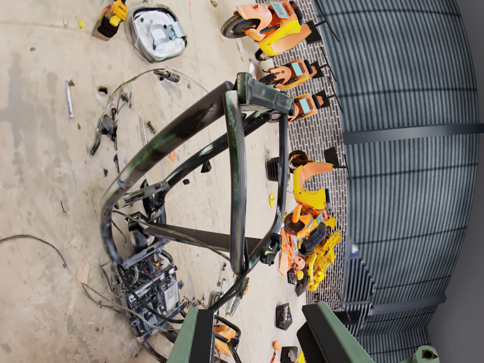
Q: Starting from the current fingertip position, how should the arm move in the gripper frame to reach the spot at 228,101 (cm)? Round it. Write numbers in words.
A: left one centimetre / up fourteen centimetres / forward fourteen centimetres
Q: Relative to my fingertips, how far to the side is the spot at 217,236 (cm)? Round it. Write numbers in words.
A: left three centimetres
Q: In the wrist view, how should the gripper be shifted to sit in line with the spot at 239,117 (cm)? Round it. Write numbers in words.
A: left zero centimetres / up thirteen centimetres
Q: how far forward must the claw go to be level with the spot at 217,236
I need it in cm. Round it. Write numbers in words.
A: thirty-three centimetres
